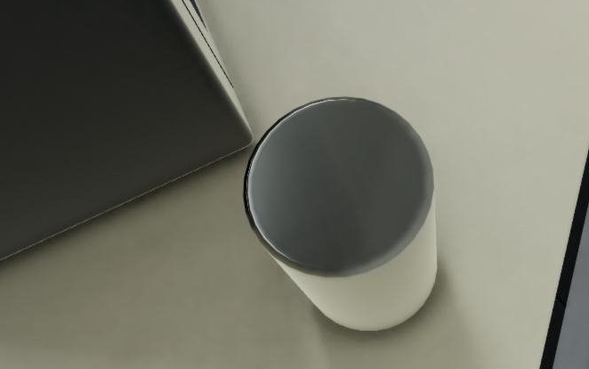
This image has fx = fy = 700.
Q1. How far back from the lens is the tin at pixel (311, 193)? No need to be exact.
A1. 18 cm

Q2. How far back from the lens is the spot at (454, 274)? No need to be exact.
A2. 25 cm

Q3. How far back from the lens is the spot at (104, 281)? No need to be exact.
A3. 28 cm

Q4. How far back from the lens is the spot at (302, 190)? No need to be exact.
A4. 18 cm

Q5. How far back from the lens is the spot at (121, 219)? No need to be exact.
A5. 29 cm

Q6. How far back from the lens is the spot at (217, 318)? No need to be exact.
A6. 26 cm

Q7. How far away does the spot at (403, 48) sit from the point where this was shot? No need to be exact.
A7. 29 cm

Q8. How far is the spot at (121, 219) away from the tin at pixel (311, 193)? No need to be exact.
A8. 13 cm

